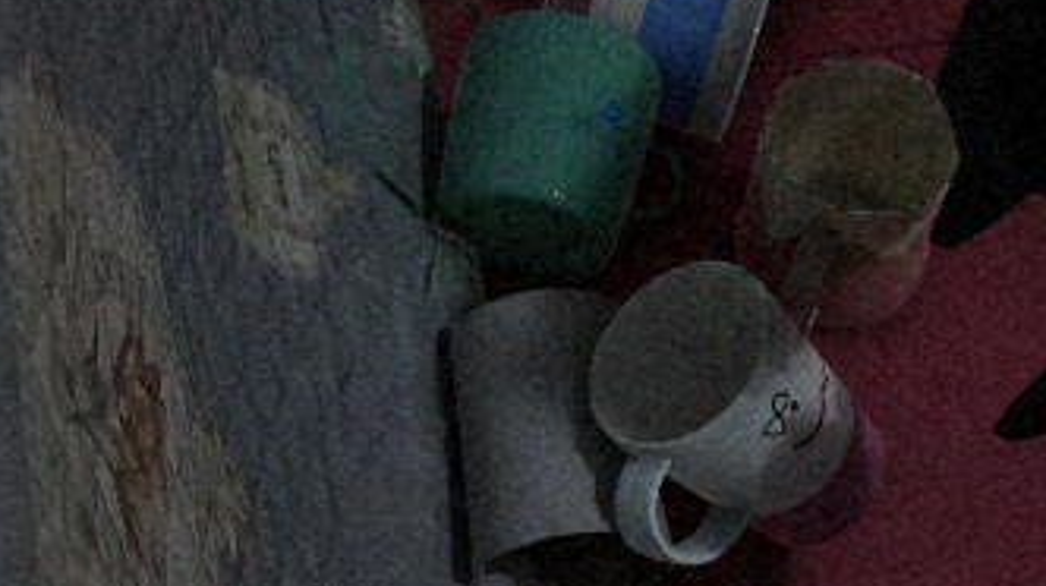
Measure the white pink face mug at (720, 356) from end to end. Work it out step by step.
Actual size ≈ 11.1 cm
Opposite edges: (698, 262), (762, 532)
Size in pixels = √((762 - 698)² + (532 - 262)²) = 277 px
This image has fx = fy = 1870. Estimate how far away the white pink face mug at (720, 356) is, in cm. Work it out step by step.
Depth = focal length × actual size / size in pixels = 1870 × 11.1 / 277 = 74.9 cm
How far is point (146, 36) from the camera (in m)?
0.65
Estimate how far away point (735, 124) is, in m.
0.89
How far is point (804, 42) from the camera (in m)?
0.90
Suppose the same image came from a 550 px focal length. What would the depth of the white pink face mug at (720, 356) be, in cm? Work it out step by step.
Depth = focal length × actual size / size in pixels = 550 × 11.1 / 277 = 22.0 cm
